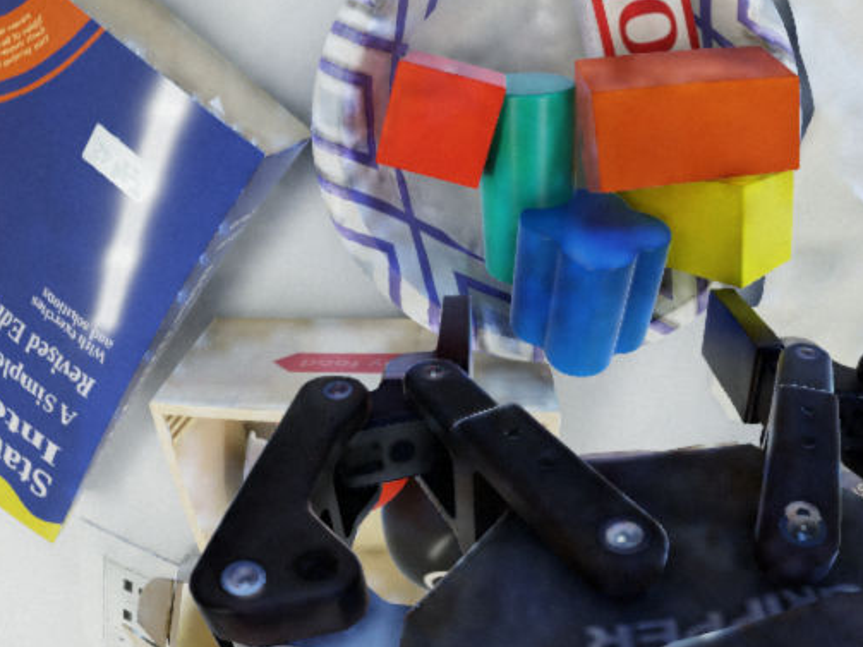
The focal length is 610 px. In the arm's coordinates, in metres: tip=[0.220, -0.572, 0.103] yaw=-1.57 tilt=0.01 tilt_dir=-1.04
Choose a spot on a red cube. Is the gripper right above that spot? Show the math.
Red cube: at (440, 138)
Going straight down, the gripper lands at: (569, 266)
Offset right in the image ≈ -0.041 m
Offset up in the image ≈ 0.049 m
Image right, in the arm's axes = (cos(yaw), sin(yaw)) = (cos(-1.57), sin(-1.57)) = (0.001, -1.000)
Image up, in the arm's axes = (-sin(yaw), cos(yaw)) = (1.000, 0.001)
Move = offset right × image right + offset up × image up = -0.041 × (0.001, -1.000) + 0.049 × (1.000, 0.001) = (0.049, 0.041) m
Goal = tip + move = (0.220, -0.572) + (0.049, 0.041) = (0.269, -0.531) m
Distance to move = √(0.049² + 0.041²) = 0.064 m
Lined up (within 0.02 m)? 0.064 ≥ 0.02, so no
